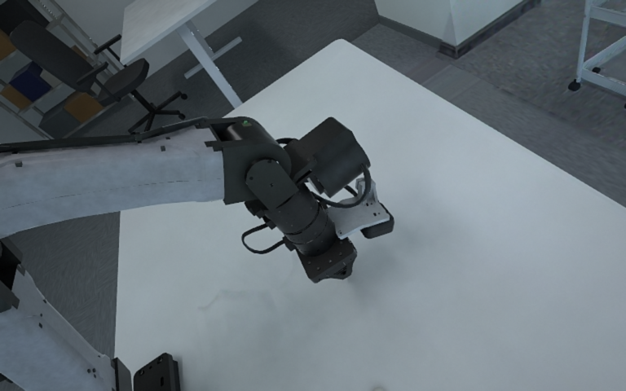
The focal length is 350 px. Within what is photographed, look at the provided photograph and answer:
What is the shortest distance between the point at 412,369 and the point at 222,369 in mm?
290

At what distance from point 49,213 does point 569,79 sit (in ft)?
6.340

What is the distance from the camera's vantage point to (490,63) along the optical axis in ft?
5.983

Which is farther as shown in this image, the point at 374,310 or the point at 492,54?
the point at 492,54

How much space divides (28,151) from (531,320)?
1.697ft

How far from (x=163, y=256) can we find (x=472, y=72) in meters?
1.777

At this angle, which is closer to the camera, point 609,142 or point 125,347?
point 125,347

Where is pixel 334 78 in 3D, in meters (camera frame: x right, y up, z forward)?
(0.057, 0.306, 0.911)

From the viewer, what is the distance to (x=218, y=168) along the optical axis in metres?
0.294

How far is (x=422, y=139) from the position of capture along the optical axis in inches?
25.59

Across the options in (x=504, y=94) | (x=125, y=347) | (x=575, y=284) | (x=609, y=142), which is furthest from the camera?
(x=504, y=94)

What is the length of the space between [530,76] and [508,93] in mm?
132

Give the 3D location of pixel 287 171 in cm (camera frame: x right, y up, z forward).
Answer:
(-2.4, 2.3, 33.0)

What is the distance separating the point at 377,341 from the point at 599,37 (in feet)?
6.364

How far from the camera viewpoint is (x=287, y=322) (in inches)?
21.28

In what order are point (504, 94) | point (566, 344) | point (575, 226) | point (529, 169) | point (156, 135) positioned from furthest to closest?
point (504, 94)
point (529, 169)
point (575, 226)
point (566, 344)
point (156, 135)

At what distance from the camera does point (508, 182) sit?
524 millimetres

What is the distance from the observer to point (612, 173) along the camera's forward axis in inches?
48.26

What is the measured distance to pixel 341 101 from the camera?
0.835 metres

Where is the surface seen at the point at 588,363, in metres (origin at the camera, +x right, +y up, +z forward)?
(0.287, -0.175, 0.363)

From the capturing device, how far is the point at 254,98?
3.399 ft

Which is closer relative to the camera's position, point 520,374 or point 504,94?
point 520,374

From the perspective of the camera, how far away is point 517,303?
1.388ft
